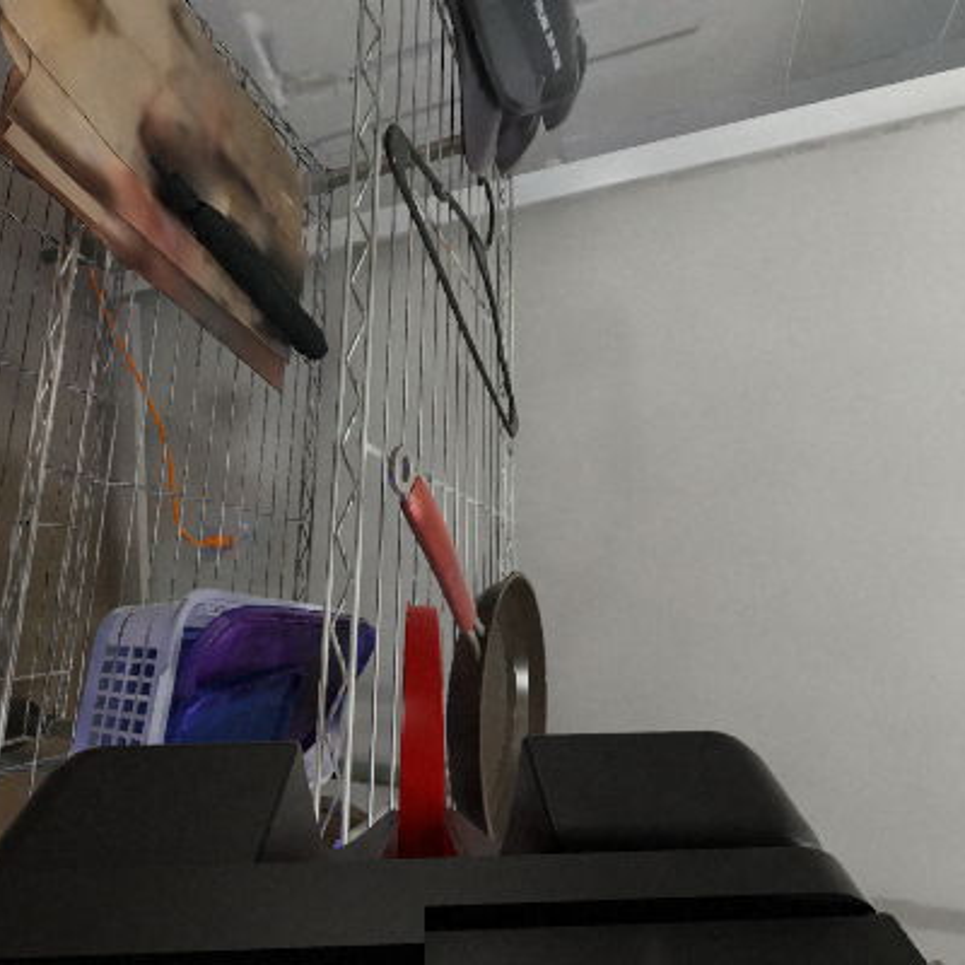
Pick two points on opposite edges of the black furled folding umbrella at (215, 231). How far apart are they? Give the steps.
Actual size ≈ 29.6 cm
Endpoints: (152, 157), (322, 356)
Size in pixels = √((322 − 152)² + (356 − 157)²) = 262 px
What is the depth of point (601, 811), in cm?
4.1
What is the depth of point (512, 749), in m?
0.624
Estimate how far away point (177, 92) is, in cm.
62.1
